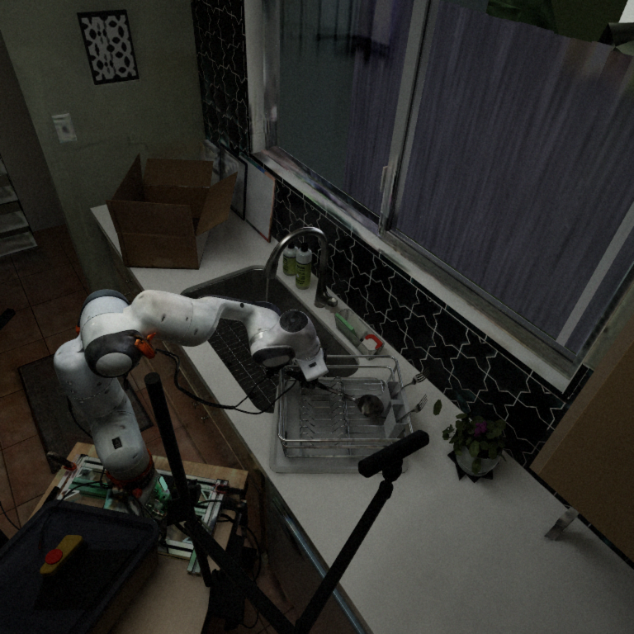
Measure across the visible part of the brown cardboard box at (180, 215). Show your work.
Real size ≈ 44.1 cm
Edge pixels: (107, 207), (225, 220)
Size in pixels = √((225 - 107)² + (220 - 207)²) = 119 px
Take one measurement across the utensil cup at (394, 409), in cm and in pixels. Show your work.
Real size ≈ 16.4 cm
Edge pixels: (389, 381), (400, 433)
Size in pixels = √((400 - 389)² + (433 - 381)²) = 53 px
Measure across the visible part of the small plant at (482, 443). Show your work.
Real size ≈ 16.3 cm
Edge pixels: (464, 413), (495, 465)
Size in pixels = √((495 - 464)² + (465 - 413)²) = 61 px
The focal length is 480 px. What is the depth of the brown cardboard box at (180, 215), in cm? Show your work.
Distance from the camera = focal length × real size / size in pixels = 480 × 44.1 / 119 = 177.9 cm
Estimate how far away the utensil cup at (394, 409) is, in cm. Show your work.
Distance from the camera = focal length × real size / size in pixels = 480 × 16.4 / 53 = 148.5 cm
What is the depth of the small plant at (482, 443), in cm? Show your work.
Distance from the camera = focal length × real size / size in pixels = 480 × 16.3 / 61 = 128.3 cm
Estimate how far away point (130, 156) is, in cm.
231.4
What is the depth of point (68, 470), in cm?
151.0
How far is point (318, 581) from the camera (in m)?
1.390
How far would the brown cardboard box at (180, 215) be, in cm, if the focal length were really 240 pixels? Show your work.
Distance from the camera = focal length × real size / size in pixels = 240 × 44.1 / 119 = 88.9 cm
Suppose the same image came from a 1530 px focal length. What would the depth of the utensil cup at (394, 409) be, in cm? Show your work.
Distance from the camera = focal length × real size / size in pixels = 1530 × 16.4 / 53 = 473.4 cm
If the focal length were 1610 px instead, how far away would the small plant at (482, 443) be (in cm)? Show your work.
Distance from the camera = focal length × real size / size in pixels = 1610 × 16.3 / 61 = 430.2 cm
